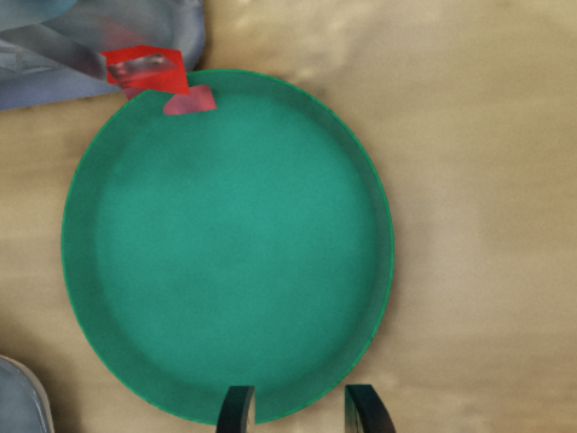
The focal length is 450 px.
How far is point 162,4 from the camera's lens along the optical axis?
0.771 ft

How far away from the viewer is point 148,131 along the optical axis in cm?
25.9

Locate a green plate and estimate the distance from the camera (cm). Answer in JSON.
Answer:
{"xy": [218, 237], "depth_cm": 25.1}

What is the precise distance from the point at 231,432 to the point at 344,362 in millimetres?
140

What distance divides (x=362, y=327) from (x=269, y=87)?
132 mm

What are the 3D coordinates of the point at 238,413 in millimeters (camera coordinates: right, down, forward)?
(-11, 43, 100)

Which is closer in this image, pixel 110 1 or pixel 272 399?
pixel 110 1

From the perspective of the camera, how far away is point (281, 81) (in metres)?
0.220

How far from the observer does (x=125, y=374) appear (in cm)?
24.9

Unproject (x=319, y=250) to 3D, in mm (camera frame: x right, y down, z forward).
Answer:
(17, 18, 238)

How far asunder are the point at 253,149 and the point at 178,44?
0.238 ft

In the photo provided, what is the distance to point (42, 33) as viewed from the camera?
19.8 cm

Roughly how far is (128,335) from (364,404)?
0.198m

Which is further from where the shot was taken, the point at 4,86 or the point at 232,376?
the point at 4,86

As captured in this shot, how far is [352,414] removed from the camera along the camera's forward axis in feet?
0.353

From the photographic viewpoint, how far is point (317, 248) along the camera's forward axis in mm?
238

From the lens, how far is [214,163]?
250 mm

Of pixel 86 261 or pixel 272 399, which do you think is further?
pixel 86 261
